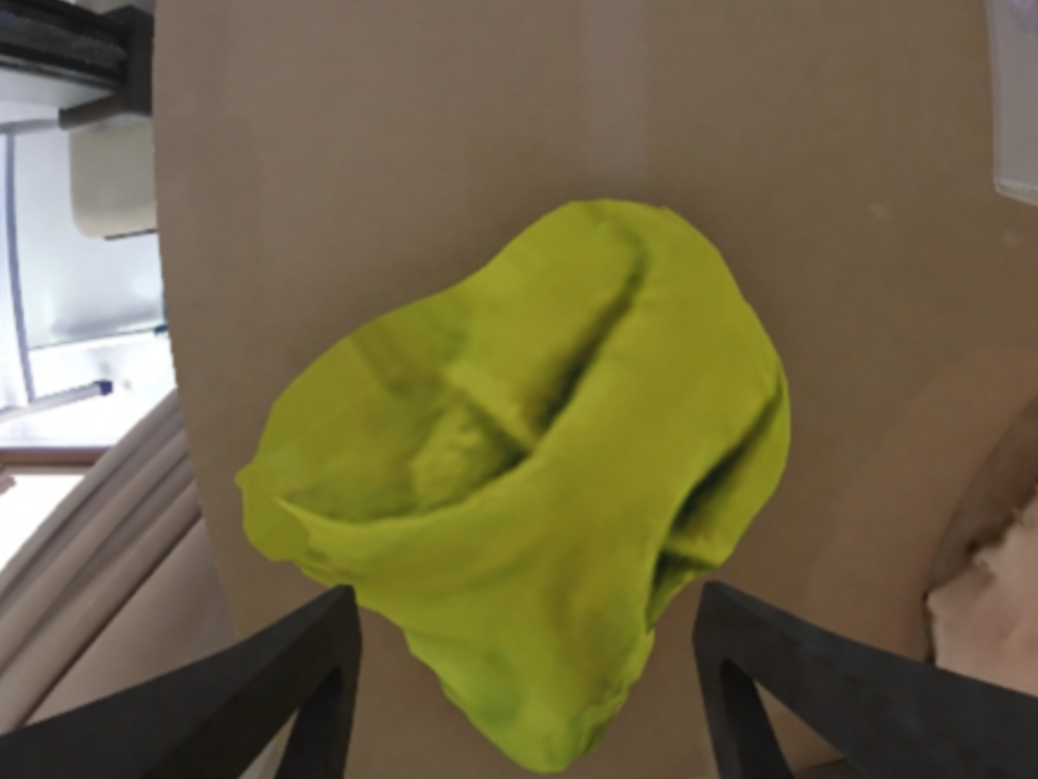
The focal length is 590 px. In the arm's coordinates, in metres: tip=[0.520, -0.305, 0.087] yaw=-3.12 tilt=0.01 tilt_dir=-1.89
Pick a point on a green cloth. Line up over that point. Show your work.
Green cloth: at (559, 452)
Going straight down, the gripper lands at: (524, 543)
Error right in the image: about 0.007 m
Error up in the image: about 0.020 m
Image right, in the arm's axes = (cos(yaw), sin(yaw)) = (cos(-3.12), sin(-3.12)) = (-1.000, -0.022)
Image up, in the arm's axes = (-sin(yaw), cos(yaw)) = (0.022, -1.000)
Move = error right * image right + error up * image up = 0.007 * (-1.000, -0.022) + 0.020 * (0.022, -1.000) = (-0.007, -0.020) m
Goal = tip + move = (0.520, -0.305) + (-0.007, -0.020) = (0.513, -0.325) m
Distance to move = sqrt((-0.007)^2 + (-0.020)^2) = 0.021 m
Lined up before the move (within 0.02 m)? 0.021 >= 0.02, so no
